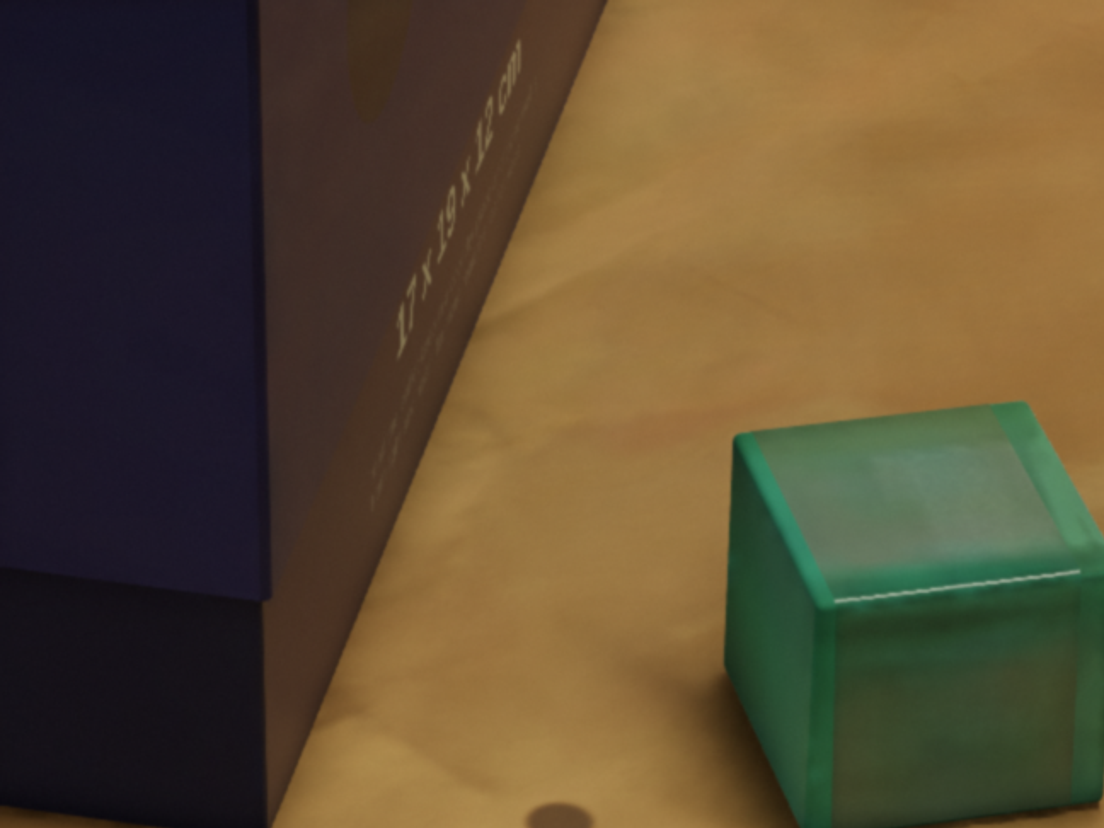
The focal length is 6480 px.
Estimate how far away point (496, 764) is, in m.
0.675
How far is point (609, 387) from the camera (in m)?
0.736
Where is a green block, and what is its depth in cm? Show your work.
Location: (963, 590)
Opposite edges: (899, 414), (946, 822)
Apparent size = sqrt((946 - 899)**2 + (822 - 414)**2) = 411 px
Real size ~ 4.4 cm
Depth = focal length * real size / apparent size = 6480 * 4.4 / 411 = 69.4 cm
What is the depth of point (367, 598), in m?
0.699
